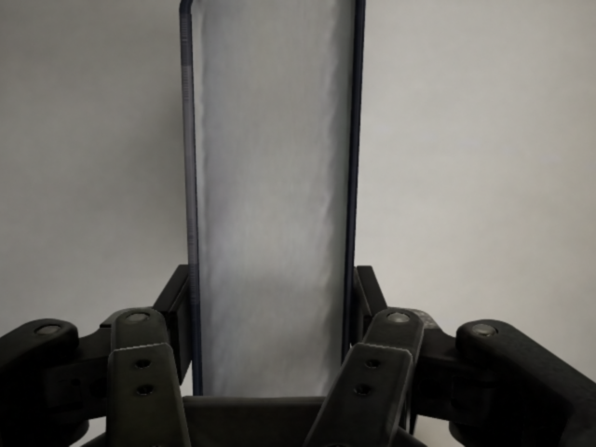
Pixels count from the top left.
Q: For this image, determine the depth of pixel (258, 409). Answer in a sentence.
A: That's 99 millimetres.
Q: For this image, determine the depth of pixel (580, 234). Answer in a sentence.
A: That's 435 millimetres.
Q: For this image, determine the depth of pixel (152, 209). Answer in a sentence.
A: That's 413 millimetres.
